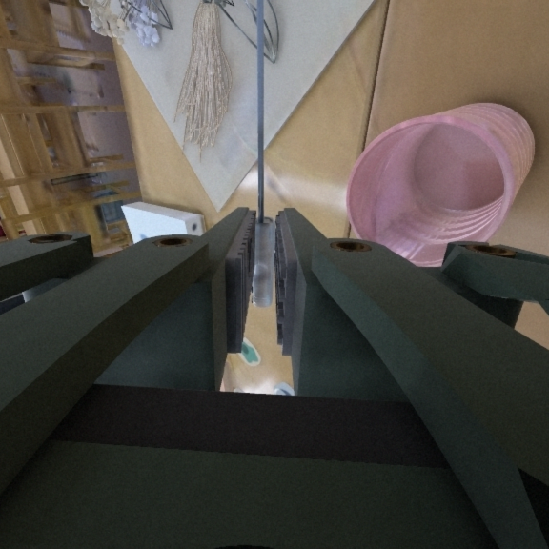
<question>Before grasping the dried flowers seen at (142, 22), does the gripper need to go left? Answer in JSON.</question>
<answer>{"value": true}</answer>
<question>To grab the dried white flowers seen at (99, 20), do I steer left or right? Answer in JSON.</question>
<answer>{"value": "left"}</answer>
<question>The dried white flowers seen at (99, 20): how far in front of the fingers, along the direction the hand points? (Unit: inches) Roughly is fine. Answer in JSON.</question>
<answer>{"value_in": 13}</answer>
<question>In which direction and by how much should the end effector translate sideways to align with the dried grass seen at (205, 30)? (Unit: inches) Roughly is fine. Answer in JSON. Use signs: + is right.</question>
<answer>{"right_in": -3}</answer>
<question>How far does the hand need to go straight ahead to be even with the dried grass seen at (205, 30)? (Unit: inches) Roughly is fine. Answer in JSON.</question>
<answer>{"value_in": 11}</answer>
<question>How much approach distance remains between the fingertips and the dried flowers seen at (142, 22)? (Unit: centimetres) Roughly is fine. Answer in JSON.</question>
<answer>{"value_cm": 34}</answer>
